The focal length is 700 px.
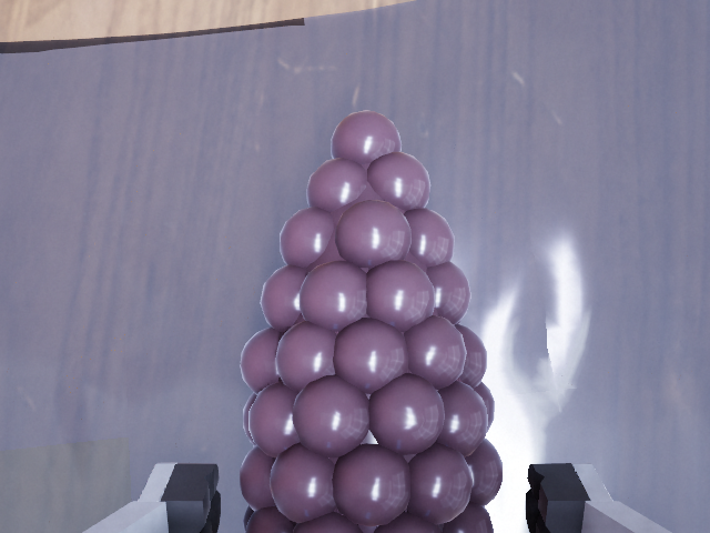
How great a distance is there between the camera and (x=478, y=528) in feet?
0.49

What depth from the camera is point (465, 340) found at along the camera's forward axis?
0.533 ft

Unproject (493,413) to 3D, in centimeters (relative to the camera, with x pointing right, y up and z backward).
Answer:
(3.3, -3.5, -16.8)

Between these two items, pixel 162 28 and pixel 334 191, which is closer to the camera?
pixel 334 191

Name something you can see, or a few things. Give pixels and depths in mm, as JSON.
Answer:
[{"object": "toy grapes", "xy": [345, 449], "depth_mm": 144}]

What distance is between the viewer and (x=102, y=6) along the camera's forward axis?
9.18 inches

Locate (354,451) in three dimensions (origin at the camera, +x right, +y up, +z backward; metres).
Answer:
(0.000, -0.038, -0.145)

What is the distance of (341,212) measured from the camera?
16.5cm

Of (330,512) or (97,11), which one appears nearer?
(330,512)

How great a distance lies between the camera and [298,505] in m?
0.14

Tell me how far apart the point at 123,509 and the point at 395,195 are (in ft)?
0.30

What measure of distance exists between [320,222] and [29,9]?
0.14 meters

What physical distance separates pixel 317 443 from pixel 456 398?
0.03 metres

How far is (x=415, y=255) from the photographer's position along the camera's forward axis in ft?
0.53

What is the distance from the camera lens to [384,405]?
144mm

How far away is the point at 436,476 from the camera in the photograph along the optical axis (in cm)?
14.3

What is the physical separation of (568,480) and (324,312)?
0.227ft

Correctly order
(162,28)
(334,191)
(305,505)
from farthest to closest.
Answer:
(162,28)
(334,191)
(305,505)
